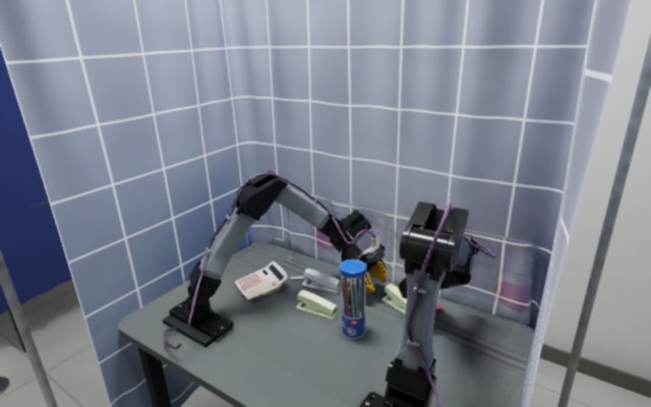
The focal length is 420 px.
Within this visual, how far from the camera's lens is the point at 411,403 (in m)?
0.791

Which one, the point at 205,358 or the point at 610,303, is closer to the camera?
the point at 205,358

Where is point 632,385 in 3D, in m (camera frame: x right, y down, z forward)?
(1.325, 0.785, 1.814)

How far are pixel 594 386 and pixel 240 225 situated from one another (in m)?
1.771

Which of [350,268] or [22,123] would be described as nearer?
[350,268]

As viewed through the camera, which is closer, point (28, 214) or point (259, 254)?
point (259, 254)

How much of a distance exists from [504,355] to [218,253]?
760 mm

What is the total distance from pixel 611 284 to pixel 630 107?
0.724 metres

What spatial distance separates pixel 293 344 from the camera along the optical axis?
3.553ft

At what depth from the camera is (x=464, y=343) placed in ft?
3.508

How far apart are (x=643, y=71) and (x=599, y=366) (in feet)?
5.006

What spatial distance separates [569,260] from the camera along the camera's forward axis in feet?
5.926

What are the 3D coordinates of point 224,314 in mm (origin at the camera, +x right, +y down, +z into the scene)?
(-290, 319, 1204)

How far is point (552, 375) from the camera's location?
6.286 ft

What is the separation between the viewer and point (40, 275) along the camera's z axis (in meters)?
2.101

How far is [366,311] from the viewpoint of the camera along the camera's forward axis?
1199 millimetres

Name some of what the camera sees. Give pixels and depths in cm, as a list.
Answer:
- pink calculator (274, 276): 134.1 cm
- light green stapler (307, 300): 119.0 cm
- clear pencil tube (357, 326): 107.7 cm
- white stapler (324, 282): 129.0 cm

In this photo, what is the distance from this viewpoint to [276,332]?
3.703 feet
